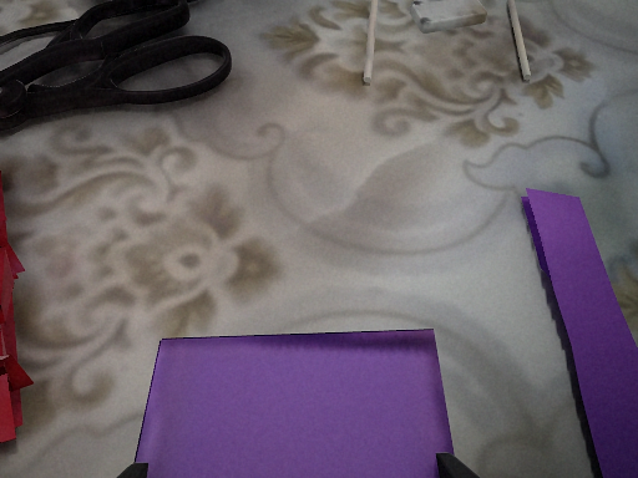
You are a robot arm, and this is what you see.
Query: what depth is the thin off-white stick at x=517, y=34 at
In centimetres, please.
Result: 33.3 cm
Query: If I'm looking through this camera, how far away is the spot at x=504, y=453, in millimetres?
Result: 190 mm
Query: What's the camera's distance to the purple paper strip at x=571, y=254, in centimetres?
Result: 23.7 cm
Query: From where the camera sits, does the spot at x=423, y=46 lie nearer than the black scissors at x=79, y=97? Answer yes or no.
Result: No
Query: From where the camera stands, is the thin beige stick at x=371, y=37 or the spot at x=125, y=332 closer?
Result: The spot at x=125, y=332
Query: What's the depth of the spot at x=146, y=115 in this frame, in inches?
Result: 11.2 in
